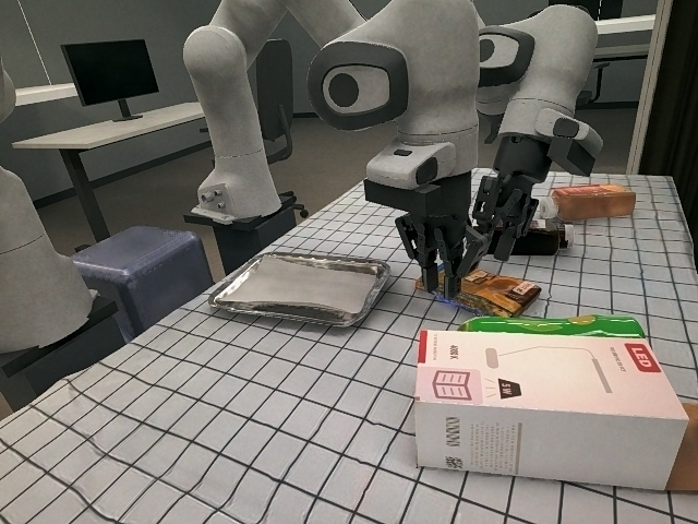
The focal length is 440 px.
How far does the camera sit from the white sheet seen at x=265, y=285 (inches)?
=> Roughly 28.2 inches
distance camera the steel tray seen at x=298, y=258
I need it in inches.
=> Roughly 30.4 inches
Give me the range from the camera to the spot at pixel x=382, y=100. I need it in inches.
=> Roughly 17.1 inches
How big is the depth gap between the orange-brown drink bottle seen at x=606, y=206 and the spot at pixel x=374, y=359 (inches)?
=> Roughly 11.1 inches
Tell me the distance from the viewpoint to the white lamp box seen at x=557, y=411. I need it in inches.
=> Roughly 13.2 inches
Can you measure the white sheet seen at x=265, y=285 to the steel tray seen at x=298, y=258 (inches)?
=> Roughly 3.3 inches
